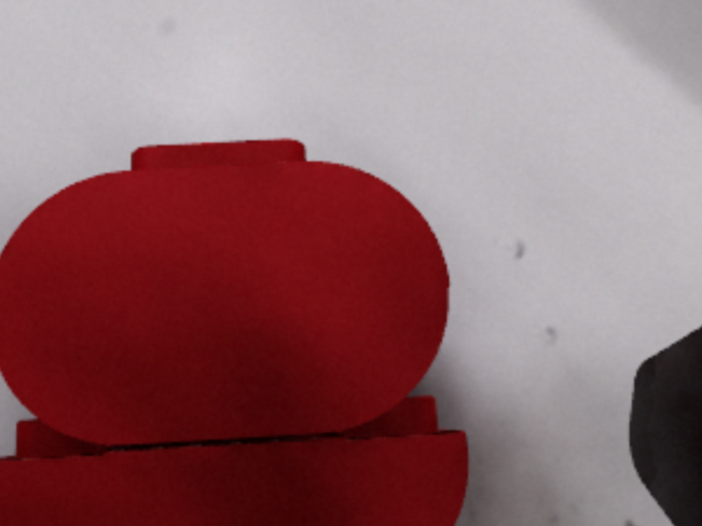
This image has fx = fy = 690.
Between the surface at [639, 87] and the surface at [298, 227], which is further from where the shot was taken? surface at [639, 87]
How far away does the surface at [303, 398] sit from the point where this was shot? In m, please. 0.092
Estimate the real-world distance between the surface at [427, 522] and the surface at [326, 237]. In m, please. 0.040
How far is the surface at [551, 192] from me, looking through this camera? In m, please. 0.135
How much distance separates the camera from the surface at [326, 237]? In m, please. 0.097
